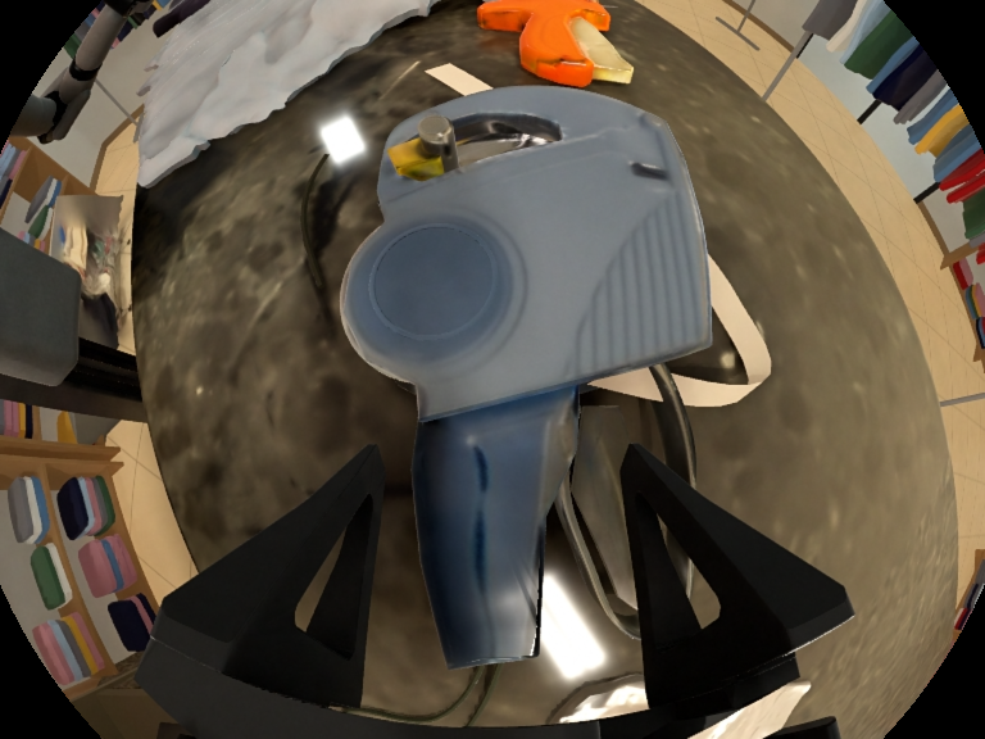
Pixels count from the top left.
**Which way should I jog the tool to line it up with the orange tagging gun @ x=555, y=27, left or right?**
Going by the photo, right.

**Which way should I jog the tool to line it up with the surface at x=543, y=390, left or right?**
Going by the photo, right.

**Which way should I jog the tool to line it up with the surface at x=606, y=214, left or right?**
Going by the photo, right.

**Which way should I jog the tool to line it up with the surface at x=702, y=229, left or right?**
Going by the photo, right.

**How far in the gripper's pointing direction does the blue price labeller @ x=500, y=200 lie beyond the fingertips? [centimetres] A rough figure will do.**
6 centimetres or so.

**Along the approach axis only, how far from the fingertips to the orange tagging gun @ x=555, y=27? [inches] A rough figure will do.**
About 8 inches along the axis.

